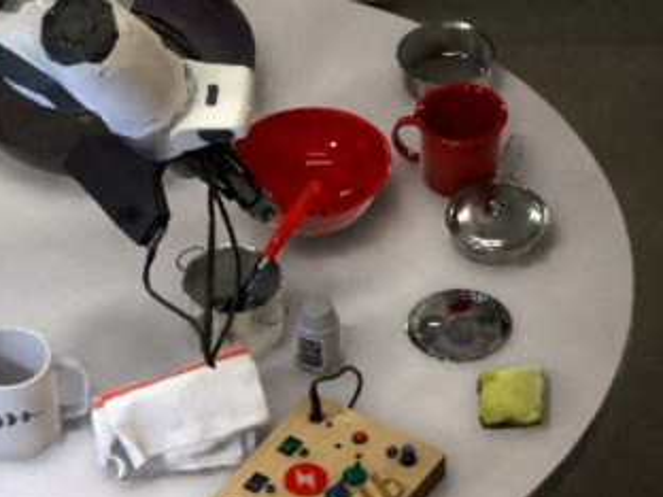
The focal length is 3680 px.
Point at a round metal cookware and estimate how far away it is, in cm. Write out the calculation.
Pixel: (506, 204)
Opposite edges: (448, 216), (547, 216)
Size in pixels = 547 - 448 = 99 px
Physical size ≈ 9.5 cm
Distance from the camera = focal length * physical size / size in pixels = 3680 * 9.5 / 99 = 353.1 cm
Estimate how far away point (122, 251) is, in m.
3.59
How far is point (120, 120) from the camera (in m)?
3.21
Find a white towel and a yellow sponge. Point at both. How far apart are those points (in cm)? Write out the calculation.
White towel: at (196, 421), depth ≈ 334.5 cm
Yellow sponge: at (523, 400), depth ≈ 337.7 cm
Difference across the image ≈ 30.2 cm
Depth difference = 337.7 - 334.5 = 3.2 cm
Distance = sqrt(difference across the image^2 + depth difference^2) = sqrt(30.2^2 + 3.2^2) = 30.4 cm
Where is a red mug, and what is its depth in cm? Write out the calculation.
Pixel: (451, 151)
Opposite edges: (420, 171), (504, 102)
Size in pixels = sqrt((504 - 420)^2 + (171 - 102)^2) = 109 px
Physical size ≈ 10.6 cm
Distance from the camera = focal length * physical size / size in pixels = 3680 * 10.6 / 109 = 357.9 cm
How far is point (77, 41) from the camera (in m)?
3.14
